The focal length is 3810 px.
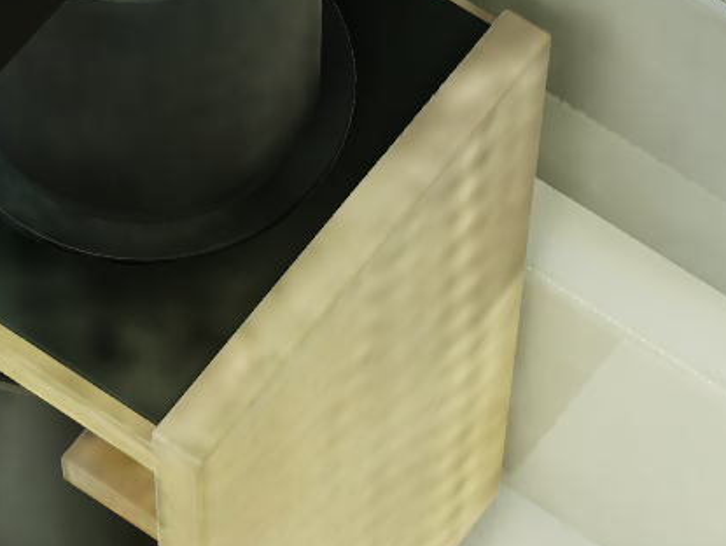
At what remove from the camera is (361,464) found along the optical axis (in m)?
0.79

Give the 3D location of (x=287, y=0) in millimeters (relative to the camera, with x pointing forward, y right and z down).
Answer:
(679, -13, -48)

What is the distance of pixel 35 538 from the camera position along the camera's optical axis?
2.713 feet

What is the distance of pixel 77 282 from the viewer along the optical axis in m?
0.72

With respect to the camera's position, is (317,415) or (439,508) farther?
(439,508)

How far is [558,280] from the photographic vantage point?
828mm

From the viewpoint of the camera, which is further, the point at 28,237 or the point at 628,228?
the point at 628,228

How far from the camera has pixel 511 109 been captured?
2.445 feet

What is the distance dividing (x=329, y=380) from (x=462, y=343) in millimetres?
77

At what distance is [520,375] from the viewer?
2.851 ft

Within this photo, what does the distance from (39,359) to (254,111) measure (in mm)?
62

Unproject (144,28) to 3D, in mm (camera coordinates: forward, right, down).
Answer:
(661, -38, -42)

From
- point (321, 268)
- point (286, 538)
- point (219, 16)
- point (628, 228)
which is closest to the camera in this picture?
point (219, 16)

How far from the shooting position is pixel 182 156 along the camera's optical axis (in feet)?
2.30

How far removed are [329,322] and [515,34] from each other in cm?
7.1

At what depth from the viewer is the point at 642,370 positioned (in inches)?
32.66

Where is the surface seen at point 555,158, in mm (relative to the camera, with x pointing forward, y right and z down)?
(829, 42, -25)

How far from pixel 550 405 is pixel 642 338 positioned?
0.180 ft

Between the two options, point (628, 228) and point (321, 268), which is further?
point (628, 228)

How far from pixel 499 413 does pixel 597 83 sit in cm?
10.8

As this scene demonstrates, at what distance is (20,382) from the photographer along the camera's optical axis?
2.360 feet

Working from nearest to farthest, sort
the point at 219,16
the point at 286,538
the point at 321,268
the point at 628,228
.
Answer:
the point at 219,16, the point at 321,268, the point at 286,538, the point at 628,228

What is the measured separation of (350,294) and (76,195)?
2.17 inches
